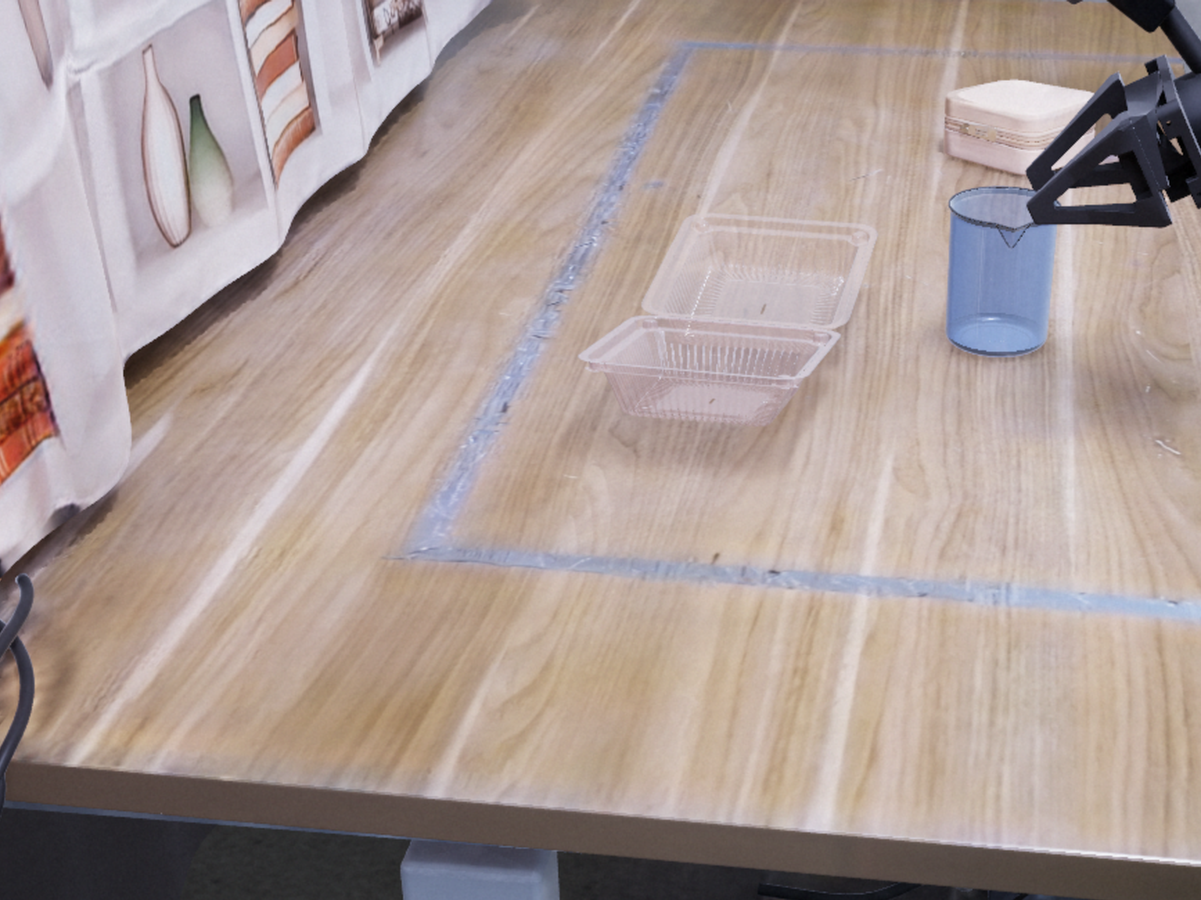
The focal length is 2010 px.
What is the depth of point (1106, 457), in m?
1.195
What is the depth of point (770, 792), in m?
0.903
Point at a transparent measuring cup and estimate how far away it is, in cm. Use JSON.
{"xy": [984, 225], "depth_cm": 127.4}
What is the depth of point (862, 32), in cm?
203.0
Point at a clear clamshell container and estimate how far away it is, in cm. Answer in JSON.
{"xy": [696, 321], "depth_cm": 129.7}
